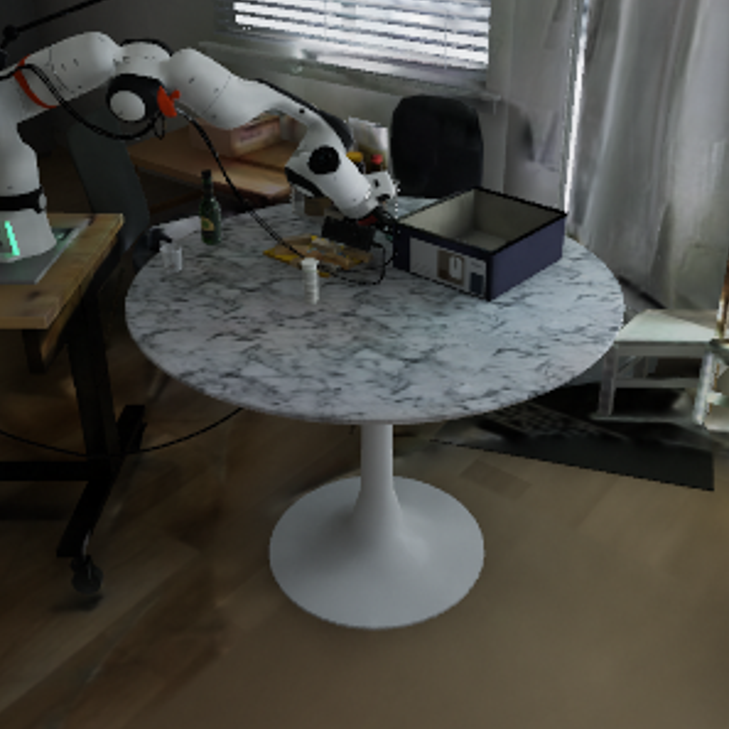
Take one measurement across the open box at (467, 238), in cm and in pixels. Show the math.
Physical size ≈ 36.3 cm
Opposite edges: (395, 218), (551, 263)
Size in the image = √((551 - 395)² + (263 - 218)²) = 162 px
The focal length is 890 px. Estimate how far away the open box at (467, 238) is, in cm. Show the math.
Distance from the camera = focal length × physical size / size in the image = 890 × 36.3 / 162 = 199.4 cm
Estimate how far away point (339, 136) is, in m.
1.926
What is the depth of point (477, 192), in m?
2.148
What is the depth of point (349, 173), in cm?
185.7
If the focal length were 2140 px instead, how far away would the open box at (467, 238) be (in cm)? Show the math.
Distance from the camera = focal length × physical size / size in the image = 2140 × 36.3 / 162 = 479.5 cm
